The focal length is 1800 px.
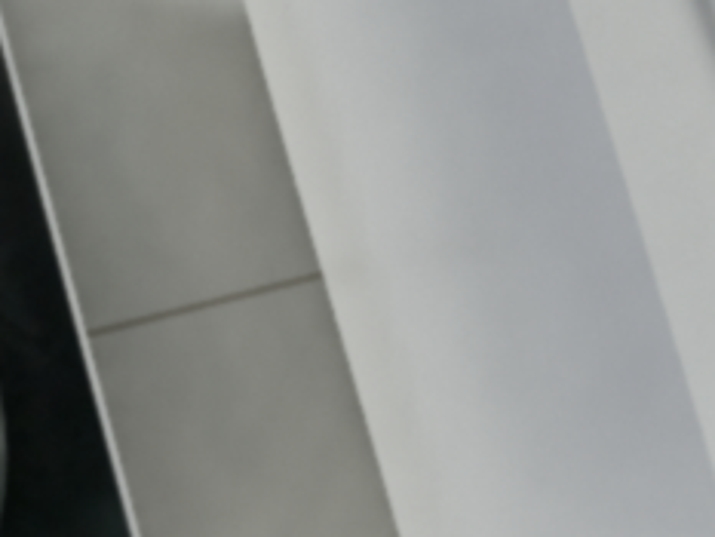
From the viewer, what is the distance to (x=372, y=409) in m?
1.268

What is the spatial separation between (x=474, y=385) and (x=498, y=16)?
10.53 inches

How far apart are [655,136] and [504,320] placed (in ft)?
0.872

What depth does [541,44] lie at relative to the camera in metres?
0.653

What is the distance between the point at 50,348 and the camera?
1.863 ft

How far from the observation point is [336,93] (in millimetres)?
1078

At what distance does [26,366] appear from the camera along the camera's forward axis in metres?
0.566

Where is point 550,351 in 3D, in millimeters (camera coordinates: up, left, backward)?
(-34, -80, -751)

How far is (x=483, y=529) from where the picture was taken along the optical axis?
0.990 metres

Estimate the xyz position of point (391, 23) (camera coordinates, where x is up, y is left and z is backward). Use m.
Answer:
(0.118, -0.016, -0.882)

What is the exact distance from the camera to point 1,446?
1.621 feet

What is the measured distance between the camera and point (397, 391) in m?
1.147

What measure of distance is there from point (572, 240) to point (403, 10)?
211 millimetres

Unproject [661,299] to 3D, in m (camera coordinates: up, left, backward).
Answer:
(-0.010, -0.099, -0.597)

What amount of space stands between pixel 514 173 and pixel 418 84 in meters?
0.137

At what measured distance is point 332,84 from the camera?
3.544ft
